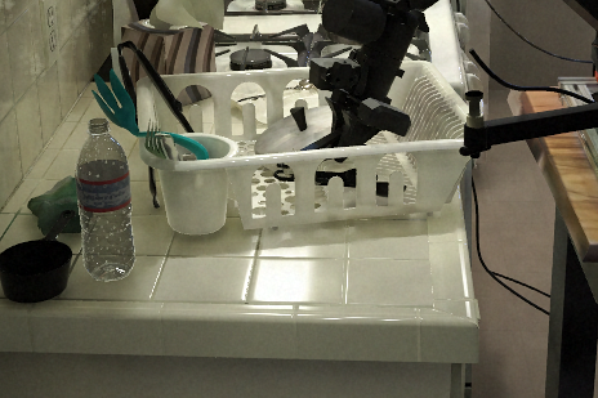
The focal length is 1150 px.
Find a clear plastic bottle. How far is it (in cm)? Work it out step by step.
Location: (116, 241)
Endpoints: (98, 117), (110, 280)
Size in the image = √((110 - 98)² + (280 - 117)²) = 163 px
Real size ≈ 19.6 cm
Distance = focal length × real size / size in the image = 1150 × 19.6 / 163 = 138.3 cm
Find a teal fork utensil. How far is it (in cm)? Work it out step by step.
Location: (128, 120)
Endpoints: (98, 74), (137, 137)
Size in the image = √((137 - 98)² + (137 - 74)²) = 74 px
Real size ≈ 9.5 cm
Distance = focal length × real size / size in the image = 1150 × 9.5 / 74 = 147.6 cm
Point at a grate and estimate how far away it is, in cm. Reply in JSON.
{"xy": [302, 45], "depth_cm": 216.8}
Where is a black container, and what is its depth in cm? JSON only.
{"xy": [31, 265], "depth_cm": 139.1}
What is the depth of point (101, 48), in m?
2.124
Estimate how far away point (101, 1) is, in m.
2.125
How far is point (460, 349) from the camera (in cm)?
127.3
